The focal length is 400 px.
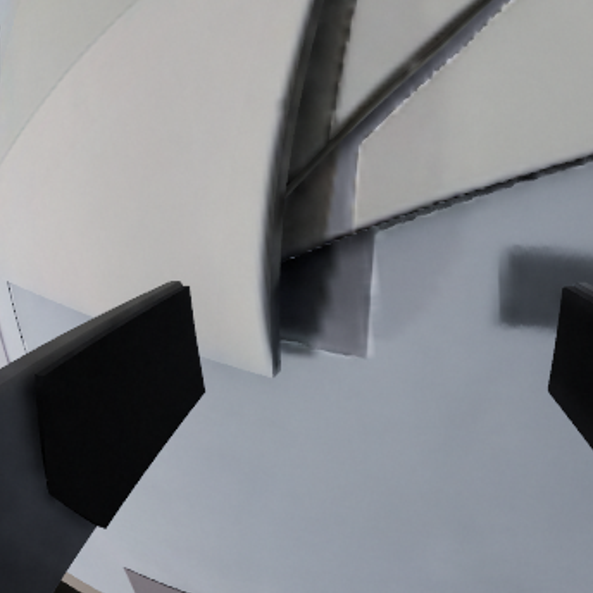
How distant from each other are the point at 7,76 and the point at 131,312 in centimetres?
26.6

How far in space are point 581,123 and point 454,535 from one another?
0.204 meters

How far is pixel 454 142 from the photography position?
5.19 inches

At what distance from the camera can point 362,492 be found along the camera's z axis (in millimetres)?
188

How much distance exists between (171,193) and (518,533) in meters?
0.230

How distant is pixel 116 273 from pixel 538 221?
18.5cm

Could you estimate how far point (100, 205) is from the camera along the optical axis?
0.178m

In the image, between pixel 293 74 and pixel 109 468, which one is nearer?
pixel 109 468

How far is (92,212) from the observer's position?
0.594 feet

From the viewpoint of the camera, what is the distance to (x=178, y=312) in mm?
90

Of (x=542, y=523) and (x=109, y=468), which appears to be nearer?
(x=109, y=468)

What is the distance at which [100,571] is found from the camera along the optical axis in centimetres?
36.0

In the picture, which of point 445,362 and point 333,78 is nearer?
point 333,78

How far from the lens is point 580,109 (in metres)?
0.110

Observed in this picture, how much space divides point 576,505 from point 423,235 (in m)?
0.155

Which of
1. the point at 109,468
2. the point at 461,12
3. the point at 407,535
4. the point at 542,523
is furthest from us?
the point at 407,535

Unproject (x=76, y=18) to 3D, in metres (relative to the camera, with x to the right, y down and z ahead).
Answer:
(-0.136, -0.153, 0.171)

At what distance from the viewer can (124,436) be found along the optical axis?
66mm

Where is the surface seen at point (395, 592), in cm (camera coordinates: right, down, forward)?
(5.0, 18.5, 19.9)

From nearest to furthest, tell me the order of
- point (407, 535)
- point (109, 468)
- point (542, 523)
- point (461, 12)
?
point (109, 468), point (461, 12), point (542, 523), point (407, 535)

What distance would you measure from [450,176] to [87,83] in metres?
0.184

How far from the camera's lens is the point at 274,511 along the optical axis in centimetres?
21.5

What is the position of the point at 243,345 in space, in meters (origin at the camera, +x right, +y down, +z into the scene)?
(-0.021, 0.019, 0.156)
